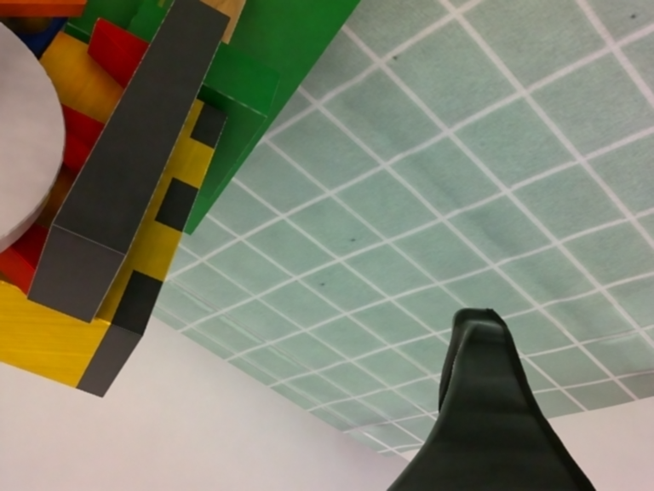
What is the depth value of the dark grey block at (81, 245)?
10 centimetres

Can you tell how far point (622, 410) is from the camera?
50 centimetres

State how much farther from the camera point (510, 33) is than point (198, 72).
14 centimetres

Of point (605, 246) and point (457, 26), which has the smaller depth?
Point (457, 26)

